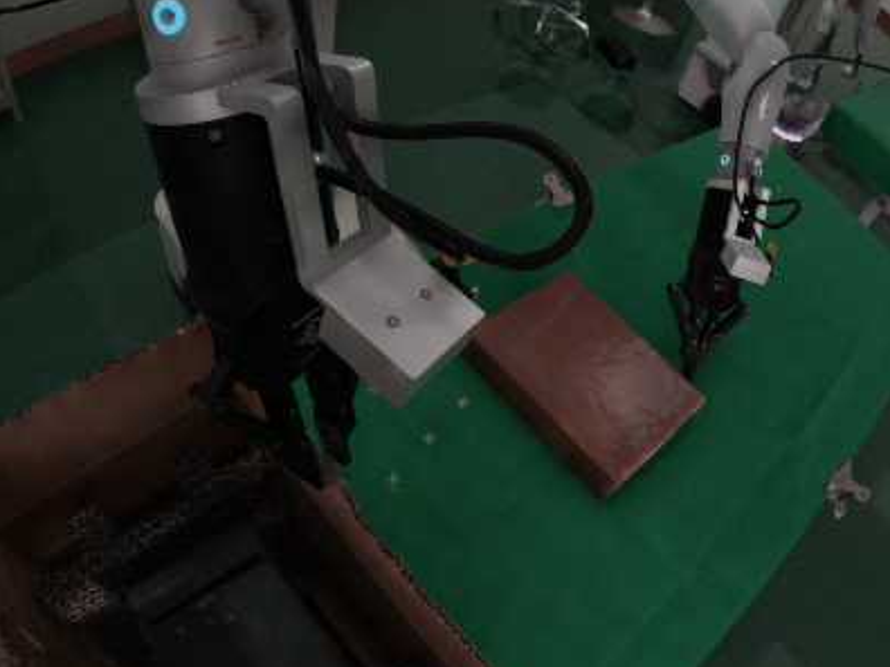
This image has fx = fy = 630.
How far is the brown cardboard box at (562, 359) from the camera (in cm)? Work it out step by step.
True span ≈ 24.0 cm
Edge pixels: (508, 305), (654, 451)
Span in the image = sqrt((654 - 508)^2 + (451 - 305)^2) = 206 px
Distance from the camera = focal length * true span / span in the image = 630 * 24.0 / 206 = 73.4 cm
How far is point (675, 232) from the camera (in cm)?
97.0
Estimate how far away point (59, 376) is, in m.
1.430
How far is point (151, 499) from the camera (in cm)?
66.2
